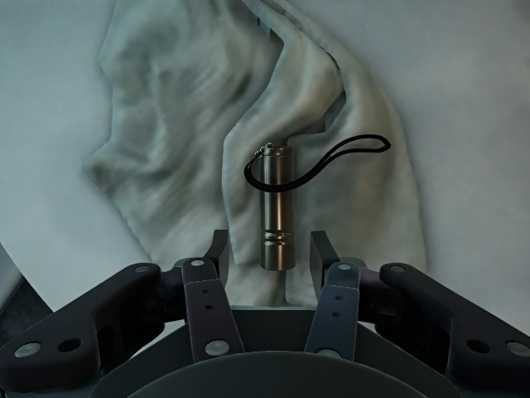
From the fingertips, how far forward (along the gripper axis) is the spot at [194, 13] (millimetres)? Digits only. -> 156
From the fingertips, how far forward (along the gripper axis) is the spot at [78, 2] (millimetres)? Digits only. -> 196
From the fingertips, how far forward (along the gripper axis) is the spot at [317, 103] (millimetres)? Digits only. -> 116
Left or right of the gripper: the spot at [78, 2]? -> left
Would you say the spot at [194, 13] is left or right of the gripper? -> left
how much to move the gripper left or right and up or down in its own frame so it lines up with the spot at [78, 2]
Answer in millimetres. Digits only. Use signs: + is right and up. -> [-172, +159]
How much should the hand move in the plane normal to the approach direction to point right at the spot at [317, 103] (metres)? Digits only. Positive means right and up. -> [+0.038, +0.071]
